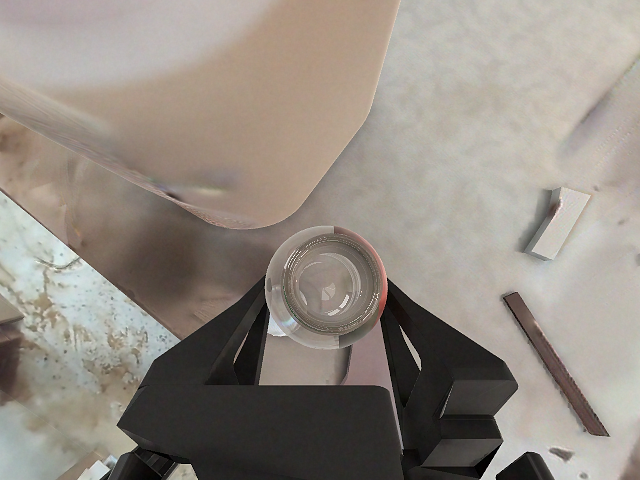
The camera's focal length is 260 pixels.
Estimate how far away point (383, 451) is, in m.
0.059
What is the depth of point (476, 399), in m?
0.078
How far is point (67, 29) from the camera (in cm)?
6.9
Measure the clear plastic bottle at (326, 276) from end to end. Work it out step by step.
True size ≈ 5.1 cm
Edges: (326, 226), (326, 349)
Apparent size = 349 − 226 = 123 px
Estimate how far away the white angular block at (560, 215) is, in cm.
32.2
